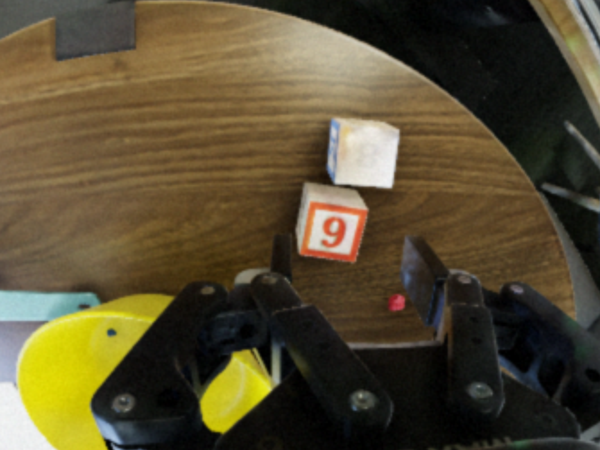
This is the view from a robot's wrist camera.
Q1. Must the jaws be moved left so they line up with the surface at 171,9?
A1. yep

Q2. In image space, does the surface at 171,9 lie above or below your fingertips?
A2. above

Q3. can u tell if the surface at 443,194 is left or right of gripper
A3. right

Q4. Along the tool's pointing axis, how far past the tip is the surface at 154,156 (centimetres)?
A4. about 5.6 centimetres

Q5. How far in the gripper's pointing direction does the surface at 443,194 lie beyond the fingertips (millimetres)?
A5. about 56 millimetres

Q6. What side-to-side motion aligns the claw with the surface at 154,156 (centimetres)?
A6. left by 9.7 centimetres

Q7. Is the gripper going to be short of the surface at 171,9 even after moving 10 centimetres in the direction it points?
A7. nope

